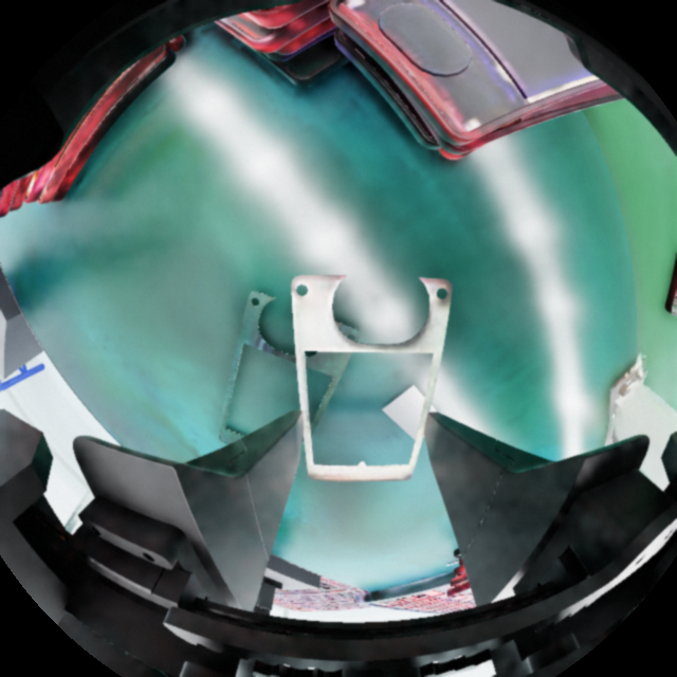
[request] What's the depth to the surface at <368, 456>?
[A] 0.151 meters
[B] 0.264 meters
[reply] A
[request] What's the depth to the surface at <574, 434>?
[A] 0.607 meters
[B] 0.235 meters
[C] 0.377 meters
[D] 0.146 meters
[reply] D
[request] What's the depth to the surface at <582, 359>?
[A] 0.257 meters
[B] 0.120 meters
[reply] B
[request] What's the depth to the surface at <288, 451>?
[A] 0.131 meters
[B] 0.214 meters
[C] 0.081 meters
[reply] C
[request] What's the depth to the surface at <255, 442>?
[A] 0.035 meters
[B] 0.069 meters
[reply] B
